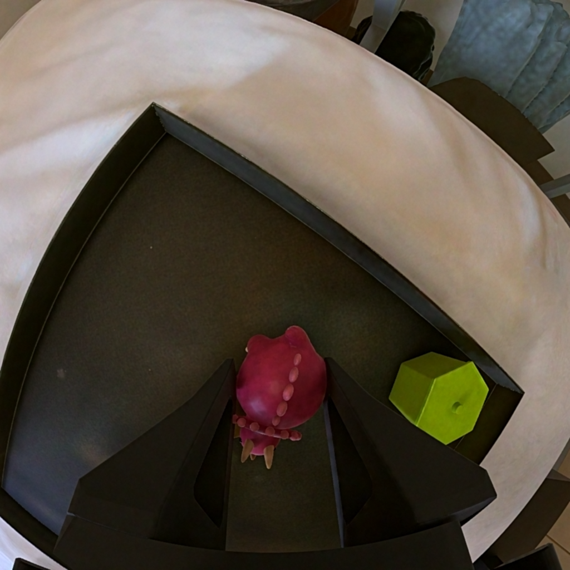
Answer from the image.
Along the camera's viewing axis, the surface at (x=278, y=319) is seventeen centimetres out.
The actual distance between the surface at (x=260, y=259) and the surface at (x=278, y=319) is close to four centimetres.
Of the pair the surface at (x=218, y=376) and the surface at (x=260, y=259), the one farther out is the surface at (x=260, y=259).
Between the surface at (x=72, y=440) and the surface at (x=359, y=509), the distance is twenty centimetres.
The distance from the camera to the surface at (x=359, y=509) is seven centimetres.
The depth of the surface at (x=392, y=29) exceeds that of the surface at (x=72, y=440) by twenty-one centimetres.
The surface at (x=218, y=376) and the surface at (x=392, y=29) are sixty-two centimetres apart.
